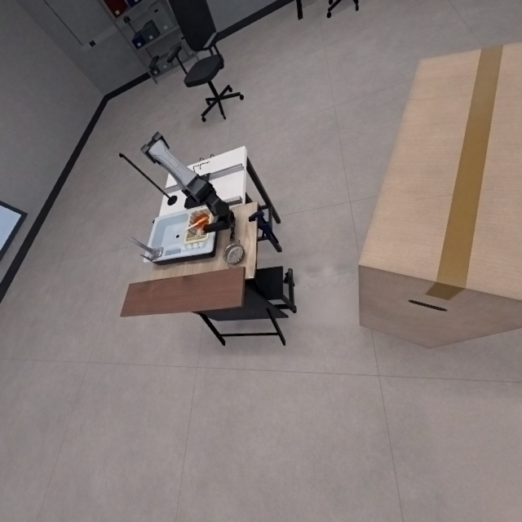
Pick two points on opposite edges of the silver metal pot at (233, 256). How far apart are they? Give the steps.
Real span: about 9.7 cm
Edge pixels: (224, 258), (243, 248)
Span in the image = sqrt((243 - 224)^2 + (258 - 248)^2) = 21 px
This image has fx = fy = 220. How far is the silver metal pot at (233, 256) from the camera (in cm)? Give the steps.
Distance = focal length * real span / span in the image = 220 * 9.7 / 21 = 101.6 cm
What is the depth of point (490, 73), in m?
0.62
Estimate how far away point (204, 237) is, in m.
1.03
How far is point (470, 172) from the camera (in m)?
0.54
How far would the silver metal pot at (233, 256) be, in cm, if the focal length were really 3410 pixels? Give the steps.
Distance = focal length * real span / span in the image = 3410 * 9.7 / 21 = 1575.1 cm
